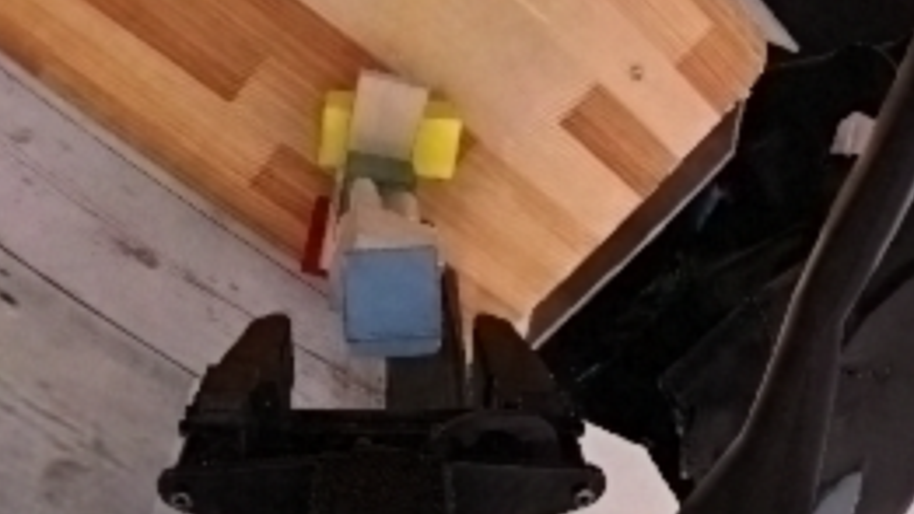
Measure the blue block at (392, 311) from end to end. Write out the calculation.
True span ≈ 3.4 cm
Opposite edges: (388, 249), (395, 356)
Span in pixels = √((395 − 388)² + (356 − 249)²) = 107 px
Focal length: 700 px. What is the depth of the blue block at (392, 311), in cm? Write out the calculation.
Depth = focal length × true span ÷ span in pixels = 700 × 3.4 ÷ 107 = 22.2 cm
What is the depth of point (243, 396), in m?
0.157
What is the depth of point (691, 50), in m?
0.307
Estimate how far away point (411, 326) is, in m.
0.206
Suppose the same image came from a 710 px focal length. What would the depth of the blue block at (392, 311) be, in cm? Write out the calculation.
Depth = focal length × true span ÷ span in pixels = 710 × 3.4 ÷ 107 = 22.6 cm
